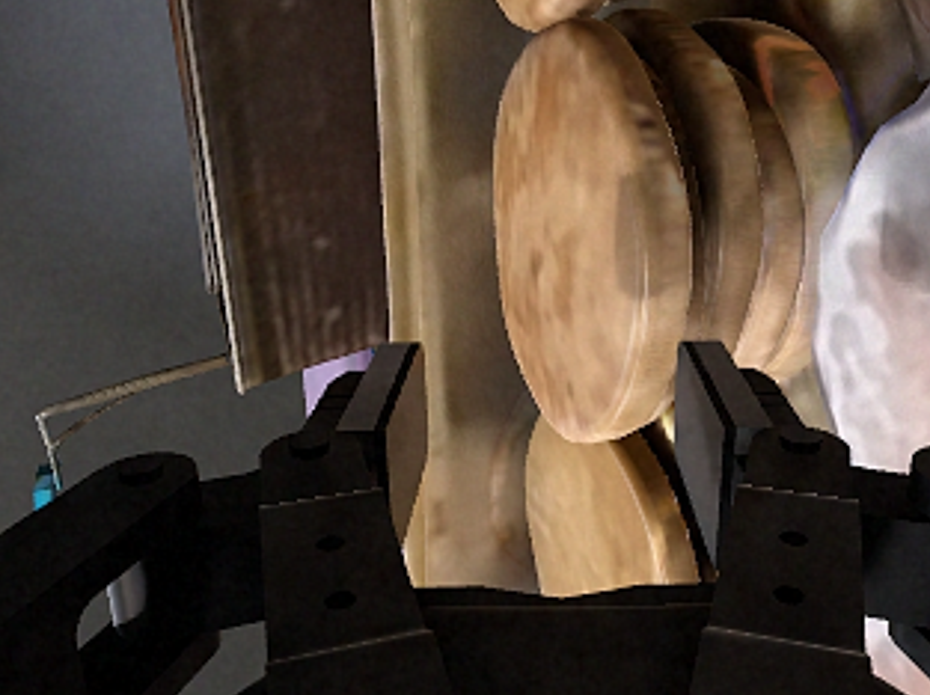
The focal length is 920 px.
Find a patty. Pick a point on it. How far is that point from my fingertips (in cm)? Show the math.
Where the fingertips would meet: at (551, 405), depth ≈ 15.4 cm
Patty: at (598, 144), depth ≈ 19.2 cm
Ahead = object depth - fingertip depth = 19.2 - 15.4 = 3.8 cm
Right of the fingertips ≈ 1.0 cm
Down from the fingertips ≈ -5.1 cm
Straight-line distance = √(ahead² + right² + down²) = √(3.8² + 1.0² + (-5.1)²) = 6.4 cm
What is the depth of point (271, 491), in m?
0.10
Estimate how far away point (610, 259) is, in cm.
19.2
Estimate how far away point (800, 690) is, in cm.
6.2
